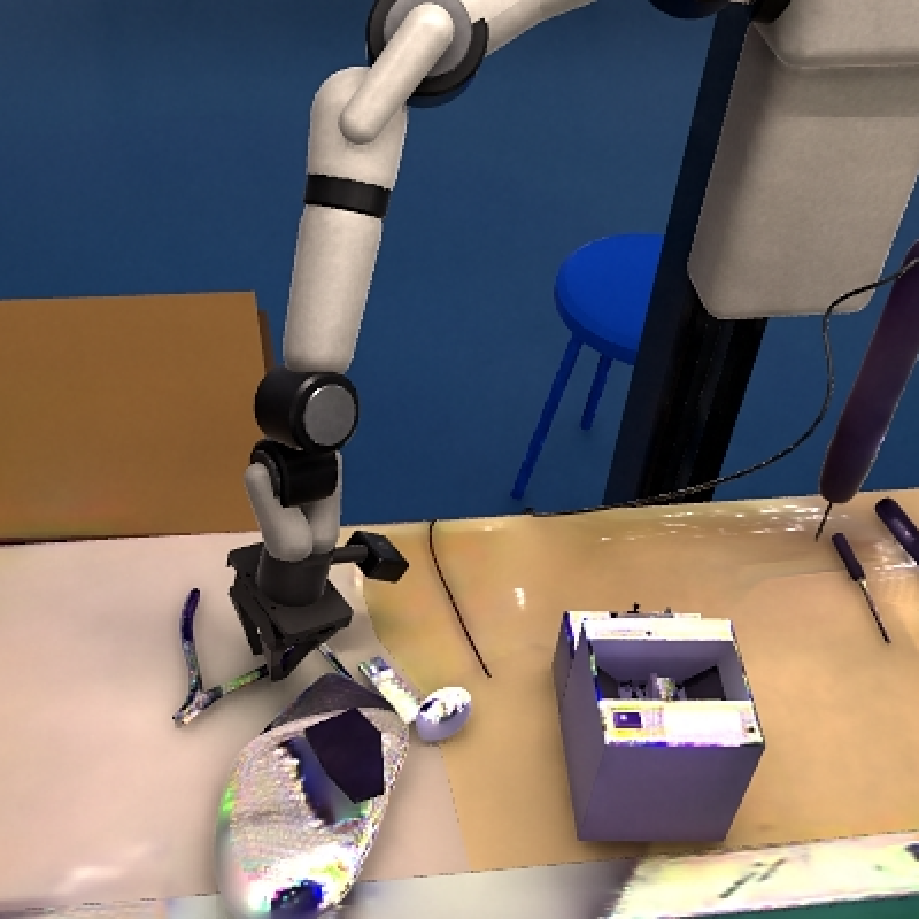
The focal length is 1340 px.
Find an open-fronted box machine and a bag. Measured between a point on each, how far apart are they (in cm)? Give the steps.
Open-fronted box machine: at (688, 784), depth ≈ 99.9 cm
Bag: at (304, 798), depth ≈ 102.4 cm
Gap in the image plane ≈ 28.7 cm
Depth gap = 102.4 − 99.9 = 2.5 cm
Distance = √(gap in the image plane² + depth gap²) = √(28.7² + 2.5²) = 28.8 cm
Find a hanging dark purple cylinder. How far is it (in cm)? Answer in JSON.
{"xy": [917, 292], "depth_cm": 91.4}
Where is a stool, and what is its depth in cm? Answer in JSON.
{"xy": [605, 315], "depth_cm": 204.2}
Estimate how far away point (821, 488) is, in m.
1.061
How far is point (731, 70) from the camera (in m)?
1.292
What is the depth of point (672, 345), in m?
1.499
